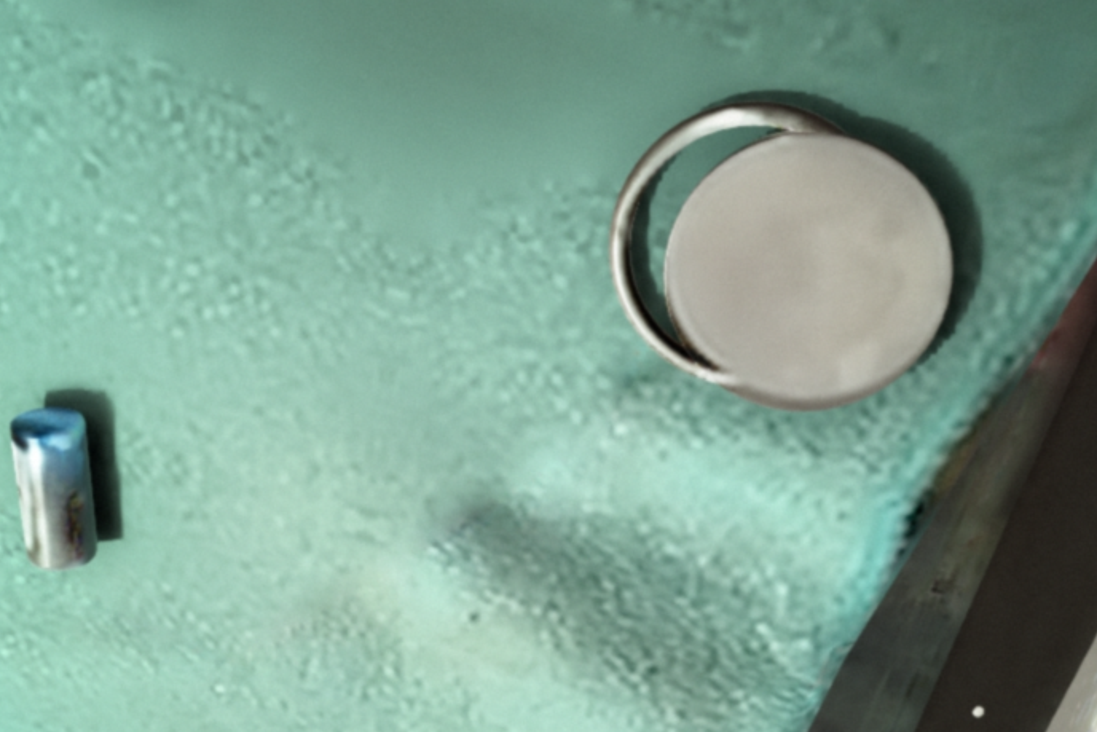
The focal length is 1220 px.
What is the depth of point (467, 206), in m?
0.178
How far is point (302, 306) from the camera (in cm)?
19.2
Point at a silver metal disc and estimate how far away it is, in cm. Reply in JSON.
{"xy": [806, 232], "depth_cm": 16.4}
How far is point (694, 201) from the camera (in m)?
0.166
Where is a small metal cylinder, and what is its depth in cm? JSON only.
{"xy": [39, 476], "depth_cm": 20.4}
